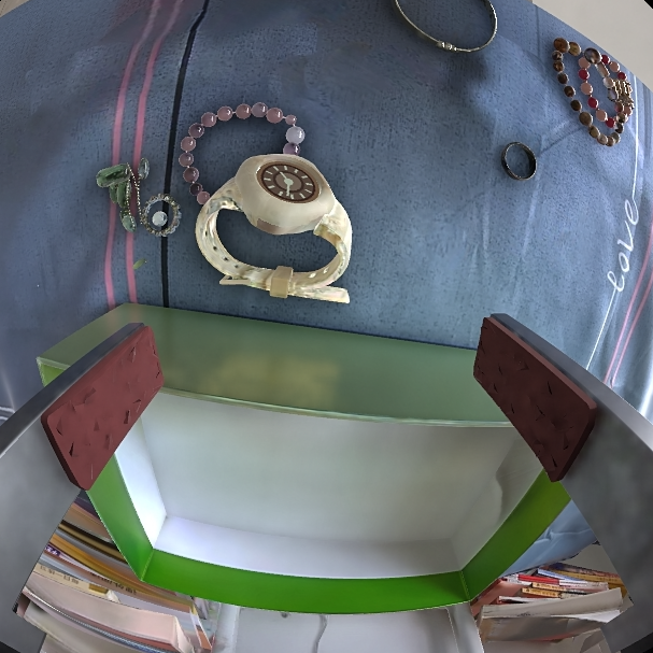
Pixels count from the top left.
The estimated depth of the brown bead bracelet located at (609, 141) from the camera is 11.8 cm.
The estimated depth of the green stone jewellery located at (124, 194) from the camera is 13.0 cm.
The estimated depth of the cream wristwatch located at (268, 179) from the camera is 11.2 cm.
The estimated depth of the thick book located at (128, 621) from the camera is 13.2 cm.
The estimated depth of the surface at (137, 467) from the camera is 17.7 cm.
The estimated depth of the surface at (310, 467) from the camera is 20.1 cm.
Of the surface at (505, 424) and the surface at (193, 330), the camera is farther from the surface at (193, 330).
